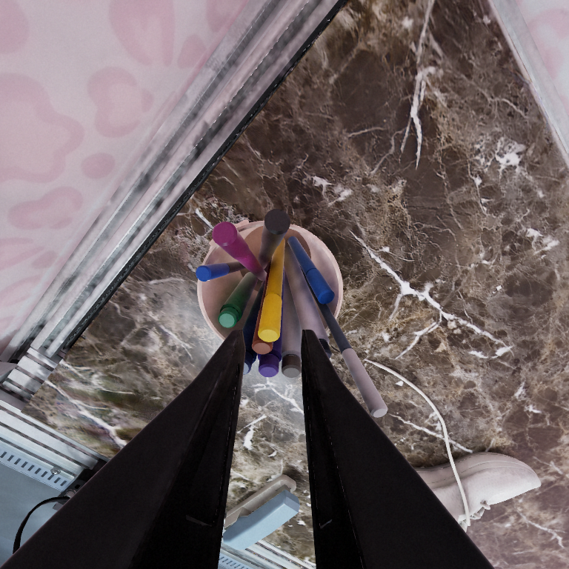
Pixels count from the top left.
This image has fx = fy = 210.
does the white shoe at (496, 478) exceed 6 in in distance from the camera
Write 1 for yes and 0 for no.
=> 1
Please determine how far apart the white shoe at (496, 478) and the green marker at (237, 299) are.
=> My estimate is 19.0 in.
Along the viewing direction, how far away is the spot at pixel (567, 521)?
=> About 16.2 in.
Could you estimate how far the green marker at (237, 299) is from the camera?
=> I'd estimate 6.2 in.
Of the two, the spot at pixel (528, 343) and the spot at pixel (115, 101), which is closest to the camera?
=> The spot at pixel (115, 101), by the look of it.
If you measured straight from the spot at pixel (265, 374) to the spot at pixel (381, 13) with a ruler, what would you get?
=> Best guess: 12.0 in.
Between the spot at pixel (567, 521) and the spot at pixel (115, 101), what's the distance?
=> Somewhere around 38.4 in.
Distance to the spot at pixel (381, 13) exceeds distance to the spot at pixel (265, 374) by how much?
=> By about 2.3 in.
